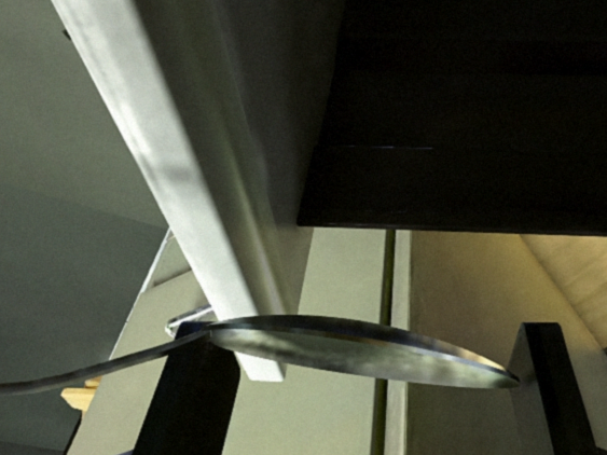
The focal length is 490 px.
Looking at this photo, what's the depth of the spoon at [293, 334]?
(A) 41.8 cm
(B) 20.6 cm
(C) 10.2 cm
C
Camera distance of the point at [90, 371]?
(A) 5.2 cm
(B) 8.7 cm
B
How far away does the point at [252, 170] sit from the point where this was shot?
(A) 35.6 cm
(B) 7.4 cm
(C) 16.2 cm
(D) 3.4 cm
C
Depth check: which is nearer the camera, the point at [456, 212] or the point at [240, 76]?
(A) the point at [456, 212]
(B) the point at [240, 76]
B
What depth would a depth sensor at the camera report for the point at [397, 312]?
(A) 32.8 cm
(B) 98.3 cm
(C) 56.8 cm
A
please estimate depth for the point at [150, 115]
(A) 11.3 cm
(B) 5.4 cm
(C) 2.6 cm
A
Is the point at [590, 269] more distant from the camera than 30 cm?
(A) No
(B) Yes
B
